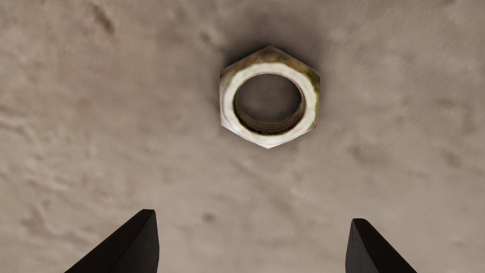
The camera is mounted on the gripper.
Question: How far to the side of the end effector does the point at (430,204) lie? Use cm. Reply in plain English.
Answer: Best guess: 7 cm to the right.

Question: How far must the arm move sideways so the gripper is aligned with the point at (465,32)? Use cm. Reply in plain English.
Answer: Something like 7 cm to the right.

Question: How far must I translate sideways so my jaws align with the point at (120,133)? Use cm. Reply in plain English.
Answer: 6 cm to the left, more or less.

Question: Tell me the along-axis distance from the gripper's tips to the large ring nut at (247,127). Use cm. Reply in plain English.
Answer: Roughly 7 cm.

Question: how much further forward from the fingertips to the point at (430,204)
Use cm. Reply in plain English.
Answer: About 8 cm along the axis.

